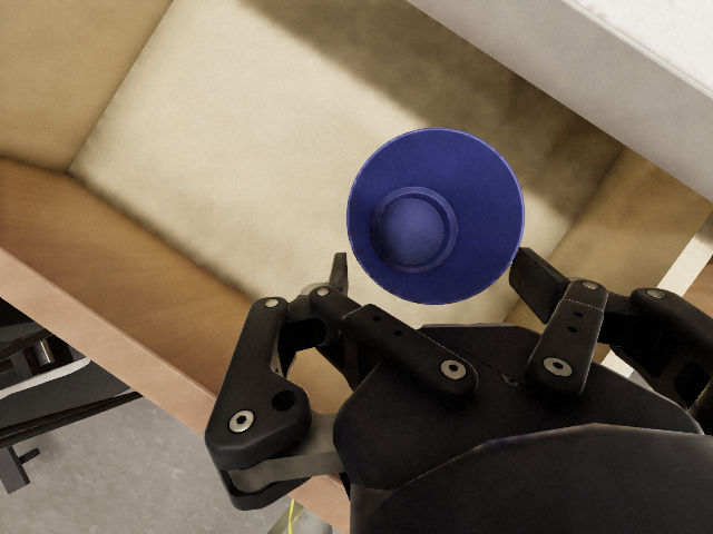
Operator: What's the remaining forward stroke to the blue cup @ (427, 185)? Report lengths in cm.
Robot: 3.4
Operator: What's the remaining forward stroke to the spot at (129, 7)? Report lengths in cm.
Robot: 12.6
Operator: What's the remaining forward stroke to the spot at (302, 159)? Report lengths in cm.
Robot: 10.1
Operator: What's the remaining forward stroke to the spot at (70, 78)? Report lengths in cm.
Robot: 9.5
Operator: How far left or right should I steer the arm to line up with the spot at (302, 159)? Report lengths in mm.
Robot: 84 left
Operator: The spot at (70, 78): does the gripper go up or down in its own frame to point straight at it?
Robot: up
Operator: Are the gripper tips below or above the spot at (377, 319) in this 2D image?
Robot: above
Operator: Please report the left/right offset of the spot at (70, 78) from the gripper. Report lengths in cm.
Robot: 24.6 left
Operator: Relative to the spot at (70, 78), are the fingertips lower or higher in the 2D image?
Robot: lower
